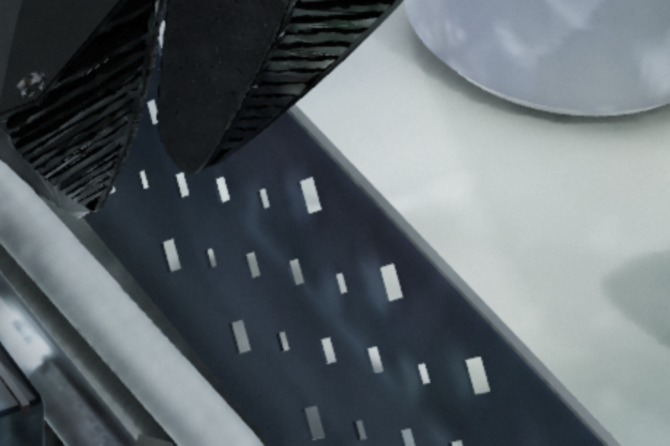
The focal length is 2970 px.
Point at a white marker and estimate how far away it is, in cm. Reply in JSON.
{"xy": [157, 391], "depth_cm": 52.6}
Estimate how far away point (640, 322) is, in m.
0.567
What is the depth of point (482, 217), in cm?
58.9
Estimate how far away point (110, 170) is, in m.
0.452
